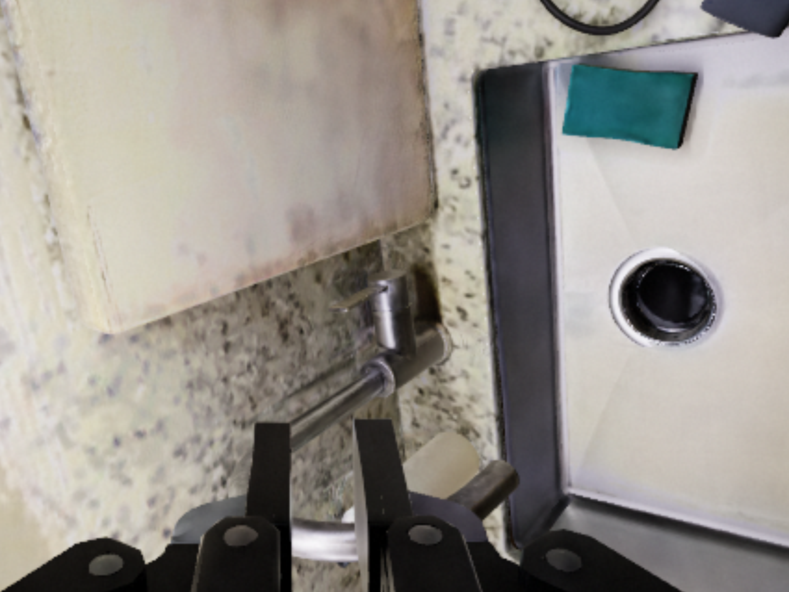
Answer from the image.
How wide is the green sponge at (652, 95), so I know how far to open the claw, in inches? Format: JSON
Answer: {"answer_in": 2.6}
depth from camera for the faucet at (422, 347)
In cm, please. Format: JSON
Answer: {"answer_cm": 74.4}
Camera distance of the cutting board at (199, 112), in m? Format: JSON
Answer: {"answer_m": 0.524}
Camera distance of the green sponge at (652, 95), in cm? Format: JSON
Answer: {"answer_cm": 69.2}
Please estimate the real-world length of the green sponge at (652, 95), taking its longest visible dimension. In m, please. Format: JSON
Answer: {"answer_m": 0.114}
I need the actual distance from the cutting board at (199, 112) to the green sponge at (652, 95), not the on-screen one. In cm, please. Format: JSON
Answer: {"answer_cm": 44.1}
